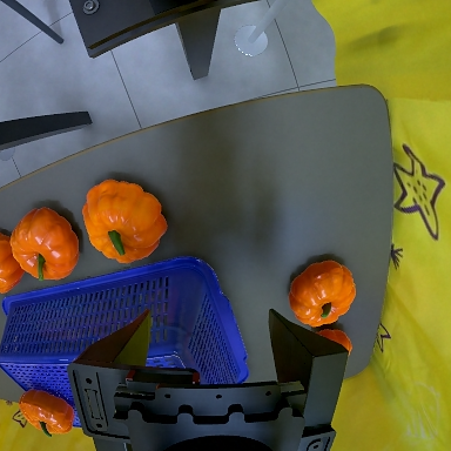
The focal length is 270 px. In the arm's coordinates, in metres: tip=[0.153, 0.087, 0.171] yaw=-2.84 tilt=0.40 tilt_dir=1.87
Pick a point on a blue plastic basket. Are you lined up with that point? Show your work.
Blue plastic basket: pixel (192, 275)
Going straight down, the gripper lands at: (207, 252)
Offset right in the image ≈ -0.017 m
Offset up in the image ≈ -0.021 m
Image right, in the arm's axes = (cos(yaw), sin(yaw)) = (cos(-2.84), sin(-2.84)) = (-0.955, -0.297)
Image up, in the arm's axes = (-sin(yaw), cos(yaw)) = (0.297, -0.955)
Move = offset right × image right + offset up × image up = -0.017 × (-0.955, -0.297) + (-0.021) × (0.297, -0.955) = (0.010, 0.025) m
New position = tip + move = (0.153, 0.087) + (0.010, 0.025) = (0.163, 0.112) m
Length of the move = √(0.010² + 0.025²) = 0.027 m
Lined up (within 0.02 m)? 0.027 ≥ 0.02, so no
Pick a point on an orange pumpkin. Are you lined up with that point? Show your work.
Orange pumpkin: pixel (312, 294)
Going straight down, the gripper lands at: (207, 252)
Offset right in the image ≈ 0.111 m
Offset up in the image ≈ -0.028 m
Image right, in the arm's axes = (cos(yaw), sin(yaw)) = (cos(-2.84), sin(-2.84)) = (-0.955, -0.297)
Image up, in the arm's axes = (-sin(yaw), cos(yaw)) = (0.297, -0.955)
Move = offset right × image right + offset up × image up = 0.111 × (-0.955, -0.297) + (-0.028) × (0.297, -0.955) = (-0.114, -0.006) m
New position = tip + move = (0.153, 0.087) + (-0.114, -0.006) = (0.039, 0.081) m
Length of the move = √((-0.114)² + (-0.006)²) = 0.114 m
Lined up (within 0.02 m)? 0.114 ≥ 0.02, so no
